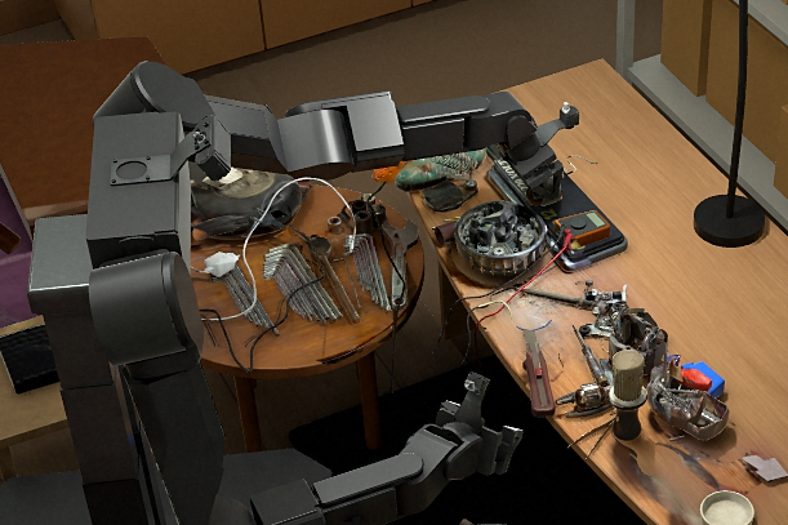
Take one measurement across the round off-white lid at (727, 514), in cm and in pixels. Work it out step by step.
Physical size: about 7.6 cm
Opposite edges: (700, 514), (754, 514)
Size in the image = 754 - 700 = 54 px
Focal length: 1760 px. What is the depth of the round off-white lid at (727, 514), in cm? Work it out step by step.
Distance from the camera = focal length * physical size / size in the image = 1760 * 7.6 / 54 = 247.7 cm
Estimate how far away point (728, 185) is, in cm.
306.2
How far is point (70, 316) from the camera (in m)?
2.30
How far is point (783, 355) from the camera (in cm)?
273.4
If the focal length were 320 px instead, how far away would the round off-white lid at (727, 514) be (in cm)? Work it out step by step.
Distance from the camera = focal length * physical size / size in the image = 320 * 7.6 / 54 = 45.0 cm
